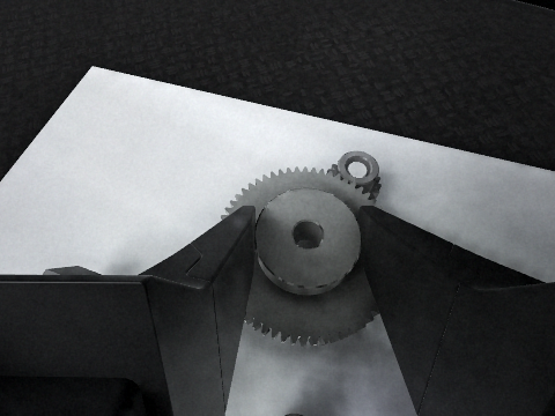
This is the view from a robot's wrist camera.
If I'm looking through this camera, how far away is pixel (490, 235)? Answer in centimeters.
14.0
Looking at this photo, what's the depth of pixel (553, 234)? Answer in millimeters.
140
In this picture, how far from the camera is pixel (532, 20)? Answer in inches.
8.2
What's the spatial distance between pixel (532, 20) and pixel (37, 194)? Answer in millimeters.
291
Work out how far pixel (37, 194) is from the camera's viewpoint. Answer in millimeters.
147
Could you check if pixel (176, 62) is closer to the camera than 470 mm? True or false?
True.
